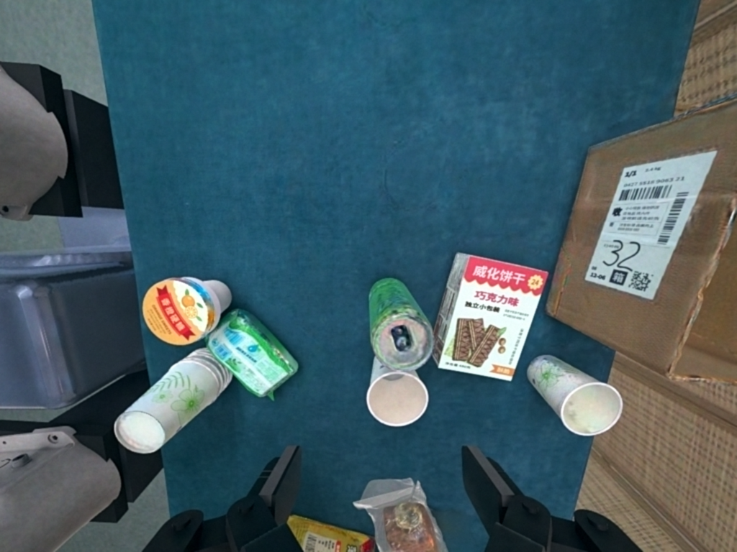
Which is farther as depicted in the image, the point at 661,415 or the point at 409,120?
the point at 661,415

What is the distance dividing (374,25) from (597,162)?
1.025ft

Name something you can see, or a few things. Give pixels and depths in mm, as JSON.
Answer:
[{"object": "bagged bread", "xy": [409, 518], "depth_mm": 371}, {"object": "green drink can", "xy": [391, 308], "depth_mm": 217}, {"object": "green wet wipes pack", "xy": [232, 333], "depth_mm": 329}]

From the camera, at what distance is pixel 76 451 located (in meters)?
0.371

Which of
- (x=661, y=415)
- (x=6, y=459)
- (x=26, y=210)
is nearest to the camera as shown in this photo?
(x=26, y=210)

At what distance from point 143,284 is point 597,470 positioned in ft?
5.600

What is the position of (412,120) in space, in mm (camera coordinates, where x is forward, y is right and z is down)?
(307, 55, -195)

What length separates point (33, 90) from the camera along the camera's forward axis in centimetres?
28.5

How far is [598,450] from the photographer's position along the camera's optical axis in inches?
43.40

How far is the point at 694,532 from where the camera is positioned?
78.0cm

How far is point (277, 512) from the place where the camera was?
3.77 inches

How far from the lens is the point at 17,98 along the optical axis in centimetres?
27.1

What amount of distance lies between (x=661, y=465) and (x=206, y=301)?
4.829 feet

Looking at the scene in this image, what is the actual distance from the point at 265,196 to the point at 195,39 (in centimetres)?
19.1

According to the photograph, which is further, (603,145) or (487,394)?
(487,394)

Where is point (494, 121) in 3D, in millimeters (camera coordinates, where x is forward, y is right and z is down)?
(307, 159, -194)

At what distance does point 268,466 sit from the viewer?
11.7 cm

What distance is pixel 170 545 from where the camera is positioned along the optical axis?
73 mm
